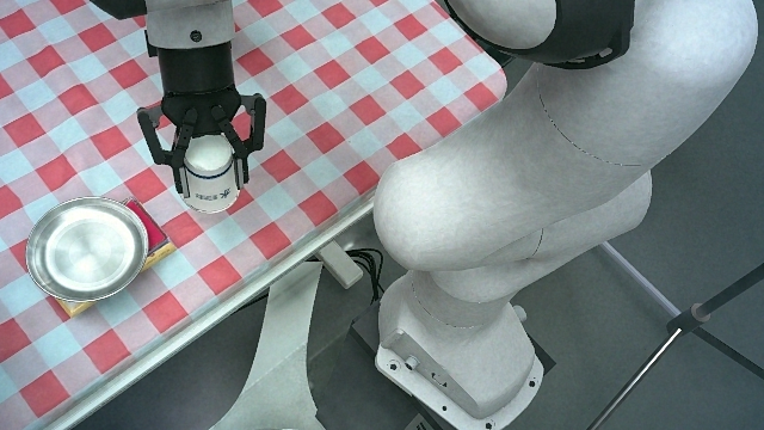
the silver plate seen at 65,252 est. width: 14.1 centimetres
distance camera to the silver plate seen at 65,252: 93.6 centimetres
